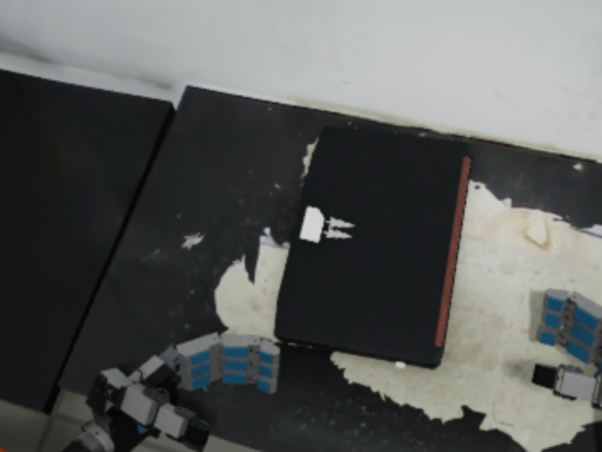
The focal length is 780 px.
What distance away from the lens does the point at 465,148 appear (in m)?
1.32

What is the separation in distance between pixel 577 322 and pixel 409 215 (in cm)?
32.6

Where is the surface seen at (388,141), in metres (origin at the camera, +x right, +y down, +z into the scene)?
(0.149, -0.145, 1.347)

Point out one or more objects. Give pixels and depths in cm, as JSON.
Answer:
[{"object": "black closed laptop", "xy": [358, 186], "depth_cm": 131.6}]

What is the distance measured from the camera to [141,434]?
3.468 feet

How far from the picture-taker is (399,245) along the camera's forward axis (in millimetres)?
1262

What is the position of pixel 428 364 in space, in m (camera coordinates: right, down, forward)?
(0.191, 0.207, 1.176)

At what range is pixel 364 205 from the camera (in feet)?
4.26

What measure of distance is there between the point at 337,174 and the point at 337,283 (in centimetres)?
19.8

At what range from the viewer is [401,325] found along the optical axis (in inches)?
47.41

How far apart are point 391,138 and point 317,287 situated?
0.979 ft

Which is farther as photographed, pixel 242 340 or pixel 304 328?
pixel 304 328

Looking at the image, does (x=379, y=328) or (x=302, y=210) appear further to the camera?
(x=302, y=210)

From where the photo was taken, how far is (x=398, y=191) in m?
1.30

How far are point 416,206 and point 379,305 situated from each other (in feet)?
0.60

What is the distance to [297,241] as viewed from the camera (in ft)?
4.21

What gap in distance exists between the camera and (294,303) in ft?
4.06

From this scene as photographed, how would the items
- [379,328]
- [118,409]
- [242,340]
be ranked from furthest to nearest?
1. [379,328]
2. [242,340]
3. [118,409]
